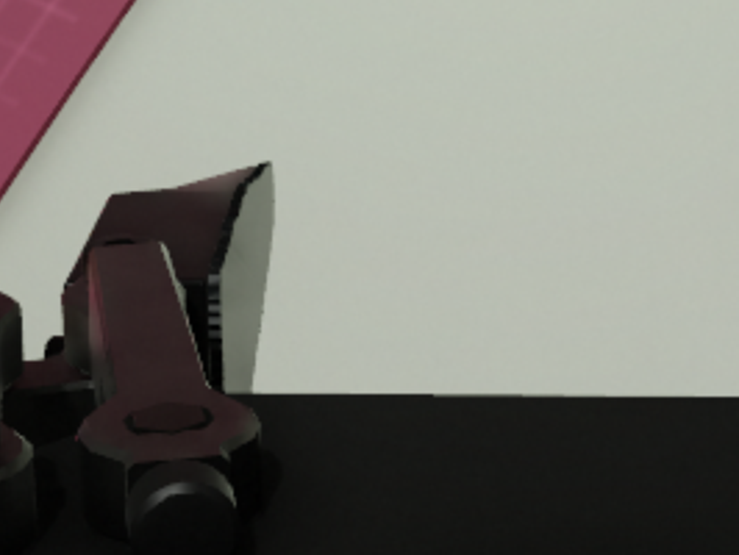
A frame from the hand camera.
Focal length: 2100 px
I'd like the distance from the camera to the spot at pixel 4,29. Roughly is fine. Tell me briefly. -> 0.41 m from the camera.
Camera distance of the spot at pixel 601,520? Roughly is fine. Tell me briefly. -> Maybe 0.13 m.
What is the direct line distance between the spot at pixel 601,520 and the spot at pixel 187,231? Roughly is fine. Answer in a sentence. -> It's about 0.07 m.
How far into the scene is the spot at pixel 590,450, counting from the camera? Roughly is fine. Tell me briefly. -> Estimated at 0.14 m.
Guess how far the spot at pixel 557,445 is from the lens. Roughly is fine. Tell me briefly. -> 0.14 m from the camera.
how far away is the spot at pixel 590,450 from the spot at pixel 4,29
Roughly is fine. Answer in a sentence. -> My estimate is 0.29 m.
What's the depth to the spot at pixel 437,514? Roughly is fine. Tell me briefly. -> Around 0.13 m.
